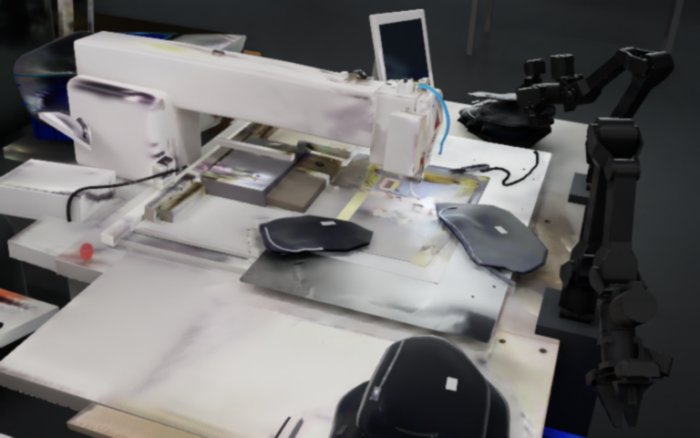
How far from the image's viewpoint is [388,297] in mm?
1586

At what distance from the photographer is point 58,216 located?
1854 millimetres

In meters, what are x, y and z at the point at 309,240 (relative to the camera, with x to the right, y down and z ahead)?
(-0.089, 0.047, 1.728)

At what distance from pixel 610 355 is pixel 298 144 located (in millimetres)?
1069

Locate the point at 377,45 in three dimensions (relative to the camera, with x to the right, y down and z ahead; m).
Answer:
(0.083, -0.516, 2.350)

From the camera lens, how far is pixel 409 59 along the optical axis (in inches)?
94.39

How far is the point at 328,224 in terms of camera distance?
1.801 metres

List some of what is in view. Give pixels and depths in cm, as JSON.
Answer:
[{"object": "dark fabric panel", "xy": [278, 241], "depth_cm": 171.5}, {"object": "thin black cable", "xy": [82, 189], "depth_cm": 180.0}, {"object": "white sewing machine", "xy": [118, 97], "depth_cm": 191.7}]

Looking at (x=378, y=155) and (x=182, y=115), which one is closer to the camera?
(x=378, y=155)

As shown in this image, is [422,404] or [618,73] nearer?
[422,404]

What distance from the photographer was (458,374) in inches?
50.81

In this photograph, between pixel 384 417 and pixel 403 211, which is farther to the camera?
pixel 403 211

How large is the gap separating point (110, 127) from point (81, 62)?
180mm

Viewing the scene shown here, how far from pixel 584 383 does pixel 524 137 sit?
0.920 meters

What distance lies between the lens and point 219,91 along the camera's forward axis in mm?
1883

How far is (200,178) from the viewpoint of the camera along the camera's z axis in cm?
191.2

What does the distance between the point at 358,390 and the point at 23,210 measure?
3.332ft

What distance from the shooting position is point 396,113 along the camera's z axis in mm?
1704
